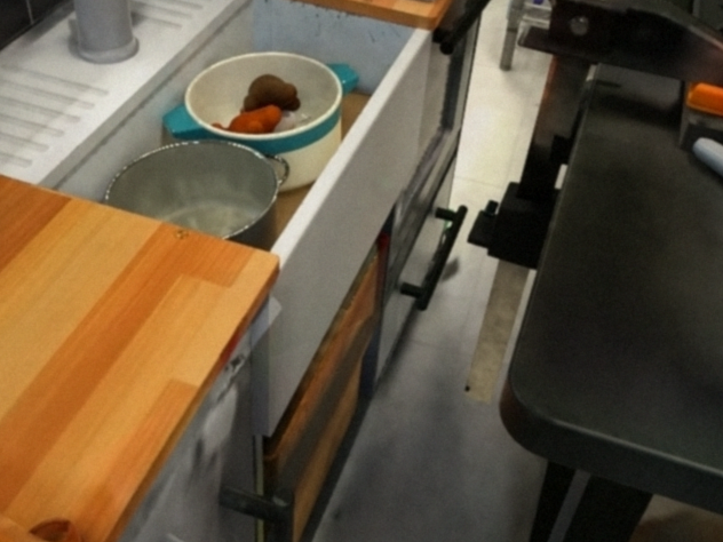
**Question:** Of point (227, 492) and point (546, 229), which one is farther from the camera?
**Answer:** point (227, 492)

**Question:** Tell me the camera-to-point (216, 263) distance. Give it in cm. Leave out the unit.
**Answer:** 50.5

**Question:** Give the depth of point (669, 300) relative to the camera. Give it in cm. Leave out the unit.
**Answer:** 29.6

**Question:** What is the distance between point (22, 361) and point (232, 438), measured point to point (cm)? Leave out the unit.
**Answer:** 16.7

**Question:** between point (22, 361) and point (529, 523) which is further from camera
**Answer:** point (529, 523)

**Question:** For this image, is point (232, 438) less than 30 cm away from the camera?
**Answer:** no

